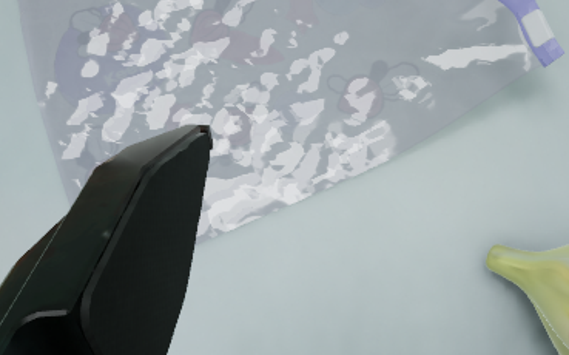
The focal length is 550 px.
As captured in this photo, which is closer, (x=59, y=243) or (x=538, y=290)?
(x=59, y=243)

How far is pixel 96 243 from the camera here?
7.3cm

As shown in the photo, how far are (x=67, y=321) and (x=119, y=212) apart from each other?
16mm

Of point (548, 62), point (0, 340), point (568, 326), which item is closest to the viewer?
point (0, 340)

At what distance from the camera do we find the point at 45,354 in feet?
0.227

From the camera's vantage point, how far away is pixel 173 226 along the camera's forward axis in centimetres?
9.4

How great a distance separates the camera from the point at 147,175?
0.085m

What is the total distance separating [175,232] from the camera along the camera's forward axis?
0.094m

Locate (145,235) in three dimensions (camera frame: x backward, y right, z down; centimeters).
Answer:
(-8.3, -1.9, 0.8)

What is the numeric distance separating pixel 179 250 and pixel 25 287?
3.1cm

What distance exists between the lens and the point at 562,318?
0.691ft

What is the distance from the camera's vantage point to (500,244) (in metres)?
0.257

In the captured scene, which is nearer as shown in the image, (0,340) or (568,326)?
(0,340)

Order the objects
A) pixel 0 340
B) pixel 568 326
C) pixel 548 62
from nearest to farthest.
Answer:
pixel 0 340 → pixel 568 326 → pixel 548 62

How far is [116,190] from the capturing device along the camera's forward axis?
0.080 m

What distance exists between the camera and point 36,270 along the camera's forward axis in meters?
0.070

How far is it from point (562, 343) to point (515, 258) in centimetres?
4.1

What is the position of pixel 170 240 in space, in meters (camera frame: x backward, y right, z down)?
(-0.092, -0.018, 0.010)

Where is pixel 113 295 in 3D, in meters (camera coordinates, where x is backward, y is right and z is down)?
(-0.073, -0.021, 0.014)
